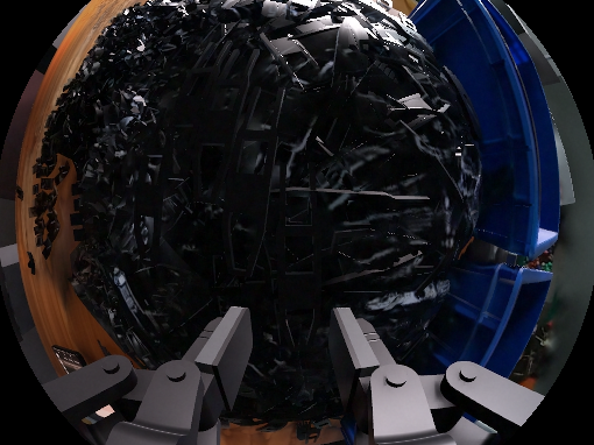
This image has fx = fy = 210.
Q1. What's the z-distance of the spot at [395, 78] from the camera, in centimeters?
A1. It's about 10.8cm away.

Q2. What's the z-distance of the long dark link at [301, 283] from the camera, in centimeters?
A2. It's about 10.2cm away.

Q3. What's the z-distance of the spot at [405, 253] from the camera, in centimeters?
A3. It's about 11.2cm away.

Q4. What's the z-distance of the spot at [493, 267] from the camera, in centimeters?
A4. It's about 11.4cm away.

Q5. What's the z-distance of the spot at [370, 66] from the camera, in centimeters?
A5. It's about 10.3cm away.

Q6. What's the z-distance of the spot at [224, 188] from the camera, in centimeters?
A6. It's about 11.4cm away.

